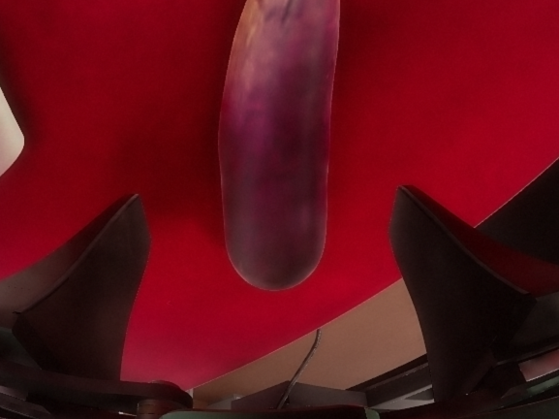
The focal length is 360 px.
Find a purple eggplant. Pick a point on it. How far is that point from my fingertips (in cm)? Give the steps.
Where the fingertips would meet: pixel (269, 212), depth ≈ 12.2 cm
Purple eggplant: pixel (289, 21), depth ≈ 8.9 cm
Forward = object depth - fingertip depth = 8.9 - 12.2 = -3.3 cm
Right of the fingertips ≈ 0.7 cm
Down from the fingertips ≈ -5.3 cm
Distance = √(forward² + right² + down²) = √((-3.3)² + 0.7² + (-5.3)²) = 6.3 cm
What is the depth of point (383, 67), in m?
0.135
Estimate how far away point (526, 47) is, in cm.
13.1
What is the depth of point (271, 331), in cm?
25.8
